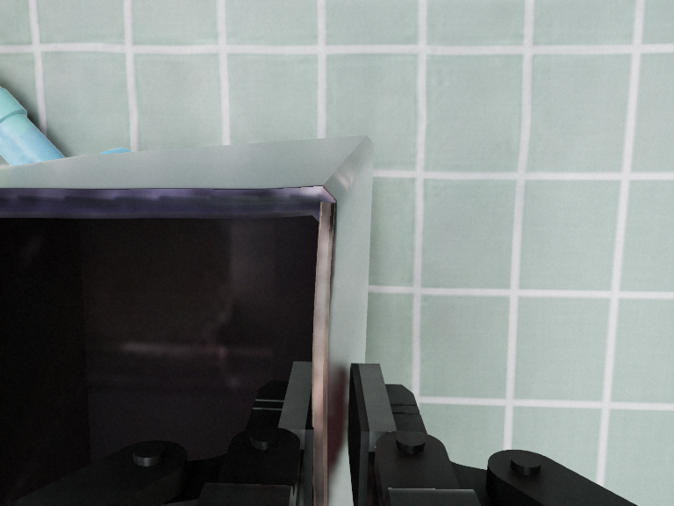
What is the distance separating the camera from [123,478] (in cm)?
10.0

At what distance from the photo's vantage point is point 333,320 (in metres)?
0.13

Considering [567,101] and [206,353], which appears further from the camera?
[567,101]

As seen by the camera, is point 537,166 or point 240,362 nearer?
point 240,362

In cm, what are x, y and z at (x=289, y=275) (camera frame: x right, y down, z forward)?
(-1.6, 0.7, 21.4)

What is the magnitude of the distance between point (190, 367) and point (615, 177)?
0.17 metres

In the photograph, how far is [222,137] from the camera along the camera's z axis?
263 mm

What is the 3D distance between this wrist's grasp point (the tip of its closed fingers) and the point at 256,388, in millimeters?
77

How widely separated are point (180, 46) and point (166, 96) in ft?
0.07

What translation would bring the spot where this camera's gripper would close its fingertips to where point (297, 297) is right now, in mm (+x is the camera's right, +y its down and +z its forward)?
(-13, -22, 64)

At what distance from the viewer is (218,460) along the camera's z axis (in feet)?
0.38

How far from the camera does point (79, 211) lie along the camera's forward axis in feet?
0.38

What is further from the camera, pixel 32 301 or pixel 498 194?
pixel 498 194

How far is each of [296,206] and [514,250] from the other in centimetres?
16.9

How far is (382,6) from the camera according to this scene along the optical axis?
0.25 m

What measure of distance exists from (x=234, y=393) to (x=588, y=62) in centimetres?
17.7

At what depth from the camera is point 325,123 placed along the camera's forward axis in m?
0.26

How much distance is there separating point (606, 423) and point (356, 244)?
0.558ft

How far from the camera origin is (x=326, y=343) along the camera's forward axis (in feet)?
0.38

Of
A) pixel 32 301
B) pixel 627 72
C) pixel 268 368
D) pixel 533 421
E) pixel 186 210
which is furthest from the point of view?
pixel 533 421

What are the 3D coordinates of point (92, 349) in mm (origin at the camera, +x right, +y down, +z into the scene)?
(-83, 33, 223)

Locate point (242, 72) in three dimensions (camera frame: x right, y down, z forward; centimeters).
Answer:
(-3.7, -7.1, 25.7)

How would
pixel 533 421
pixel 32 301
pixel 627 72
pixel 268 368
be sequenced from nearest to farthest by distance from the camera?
pixel 32 301
pixel 268 368
pixel 627 72
pixel 533 421

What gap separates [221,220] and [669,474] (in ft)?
0.70

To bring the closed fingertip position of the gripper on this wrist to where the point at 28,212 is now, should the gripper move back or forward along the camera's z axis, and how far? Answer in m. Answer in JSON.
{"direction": "back", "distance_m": 0.035}

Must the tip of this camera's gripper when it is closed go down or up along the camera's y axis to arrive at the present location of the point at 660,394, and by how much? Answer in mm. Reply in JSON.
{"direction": "down", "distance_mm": 21}

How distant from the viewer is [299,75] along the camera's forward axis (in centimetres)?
25.7
